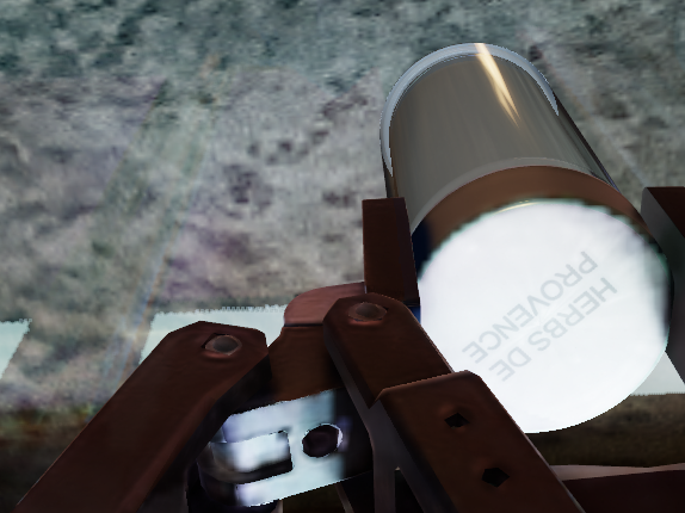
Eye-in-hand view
Query: What's the camera's distance to the point at x=542, y=227 (centimeters)?
Result: about 14.4 centimeters
Query: What's the camera's distance to the point at x=523, y=500 (centimeters)?
Result: about 8.5 centimeters
Query: What's the camera's distance to the point at x=439, y=362 (centimeters)?
Result: about 11.2 centimeters
